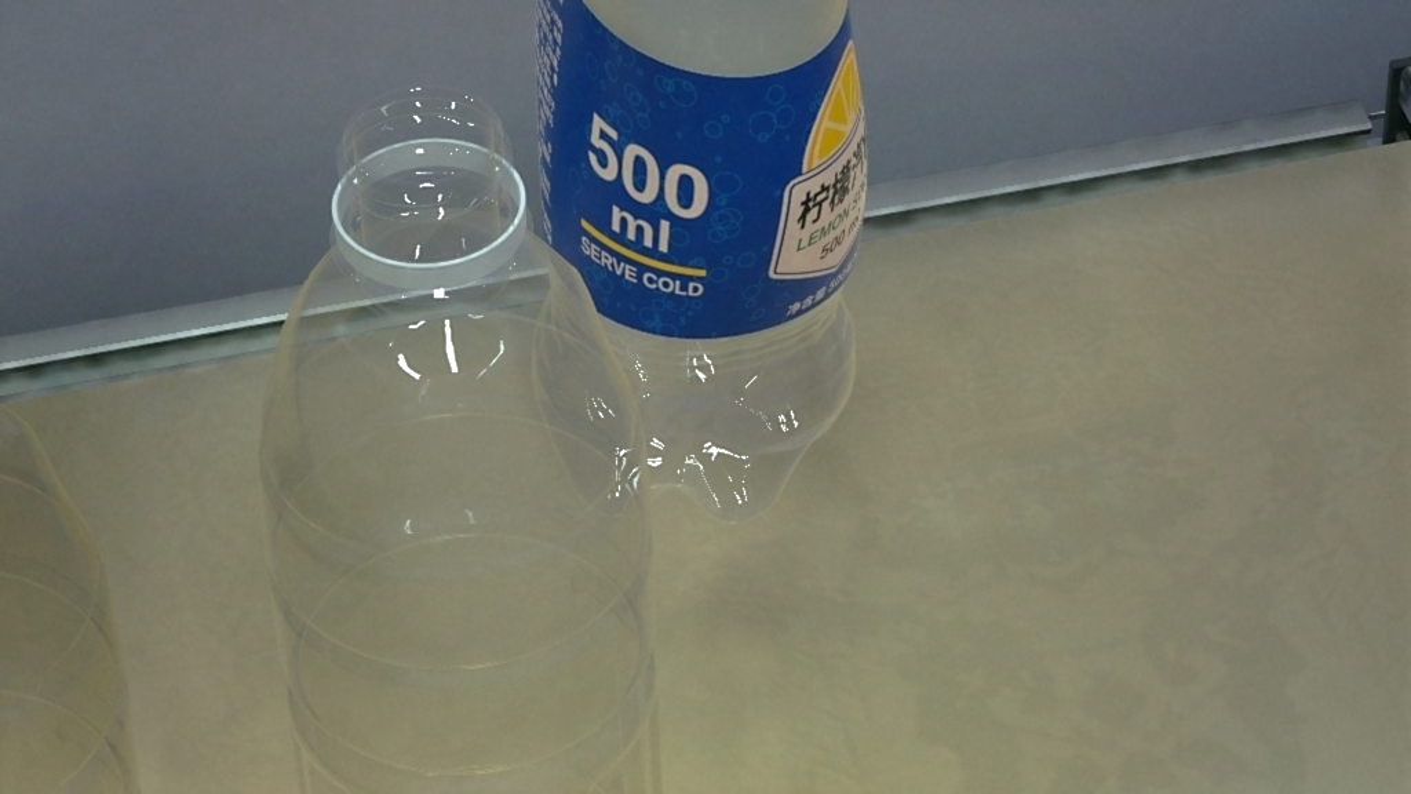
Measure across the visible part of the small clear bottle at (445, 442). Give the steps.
Physical size: about 6.3 cm
Edge pixels: (257, 450), (644, 434)
Size in pixels = sqrt((644 - 257)^2 + (450 - 434)^2) = 387 px
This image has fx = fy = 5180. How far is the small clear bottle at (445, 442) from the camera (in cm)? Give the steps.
Depth = focal length * physical size / size in pixels = 5180 * 6.3 / 387 = 84.3 cm
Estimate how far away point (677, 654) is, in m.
1.008
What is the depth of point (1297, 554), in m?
1.022
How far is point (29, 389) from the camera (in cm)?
110.6
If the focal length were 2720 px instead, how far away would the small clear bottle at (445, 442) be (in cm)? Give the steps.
Depth = focal length * physical size / size in pixels = 2720 * 6.3 / 387 = 44.3 cm
